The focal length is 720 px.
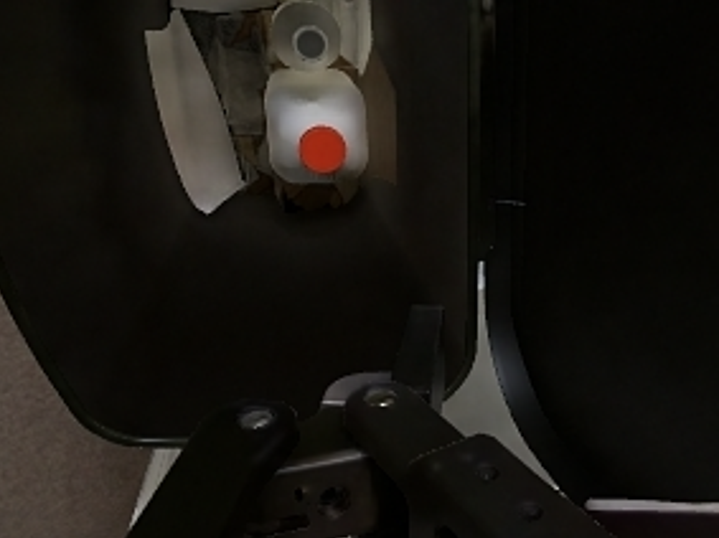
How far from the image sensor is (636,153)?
1.068ft

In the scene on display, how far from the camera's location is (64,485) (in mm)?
1138

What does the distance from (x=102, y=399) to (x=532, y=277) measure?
0.269 meters

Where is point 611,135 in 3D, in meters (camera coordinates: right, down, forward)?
(0.129, -0.067, 0.343)

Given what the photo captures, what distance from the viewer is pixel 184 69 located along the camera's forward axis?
0.837 metres

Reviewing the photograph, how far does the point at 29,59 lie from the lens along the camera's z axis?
0.476 meters

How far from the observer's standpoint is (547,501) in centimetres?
8.3

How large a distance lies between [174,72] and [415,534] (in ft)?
2.562

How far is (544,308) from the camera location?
43.4 cm

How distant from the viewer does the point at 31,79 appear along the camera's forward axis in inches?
18.88

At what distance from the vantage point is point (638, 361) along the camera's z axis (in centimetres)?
34.9

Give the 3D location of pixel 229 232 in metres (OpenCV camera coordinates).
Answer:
(-0.122, -0.039, 0.791)
